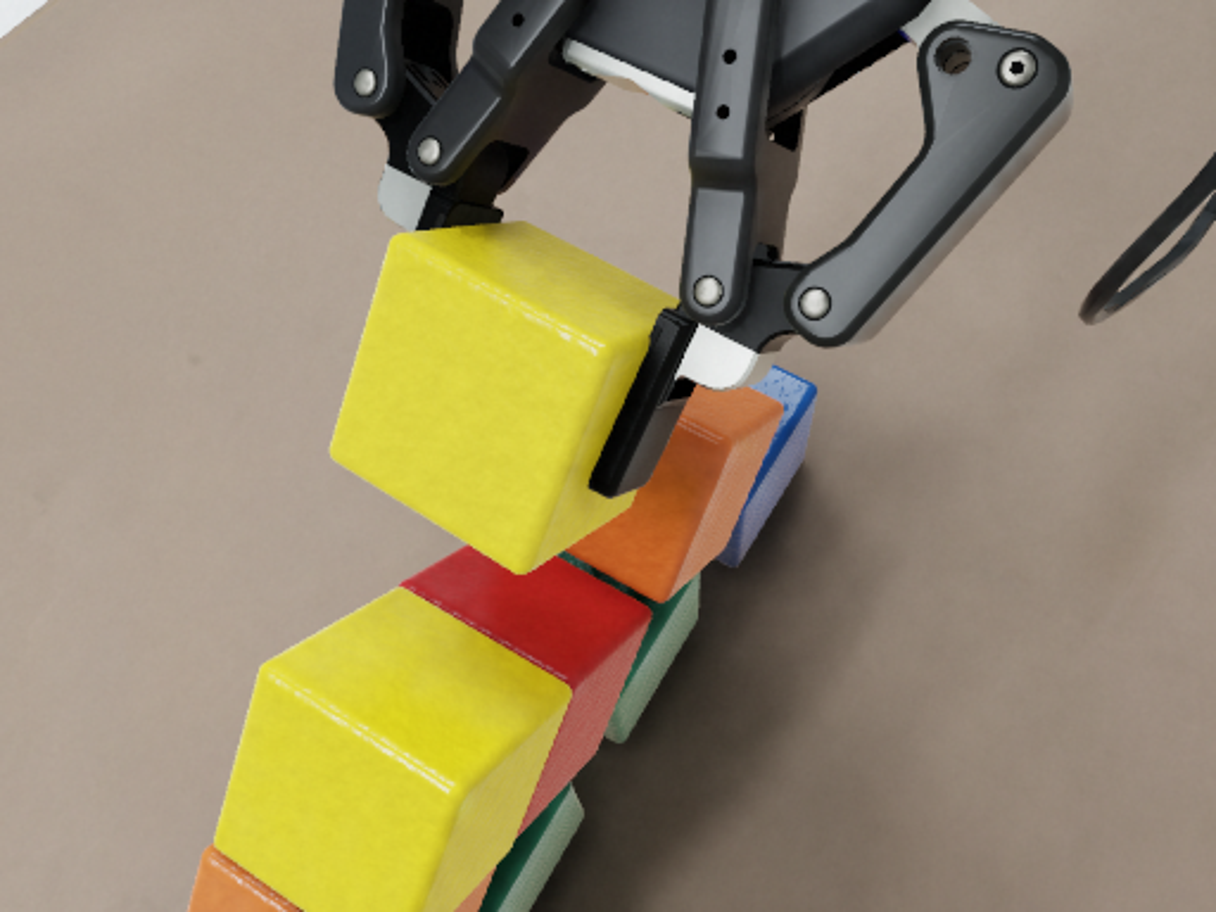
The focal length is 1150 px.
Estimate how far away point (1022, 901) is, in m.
0.33
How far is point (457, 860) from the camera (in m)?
0.23
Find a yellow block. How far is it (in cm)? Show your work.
Pixel: (473, 374)
Endpoints: (359, 350), (612, 424)
Size in the image = sqrt((612 - 359)^2 + (424 - 350)^2) = 264 px
Actual size: about 5.0 cm
Distance from the camera = focal length * actual size / size in the image = 1150 * 5.0 / 264 = 21.8 cm
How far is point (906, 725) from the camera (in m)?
0.35
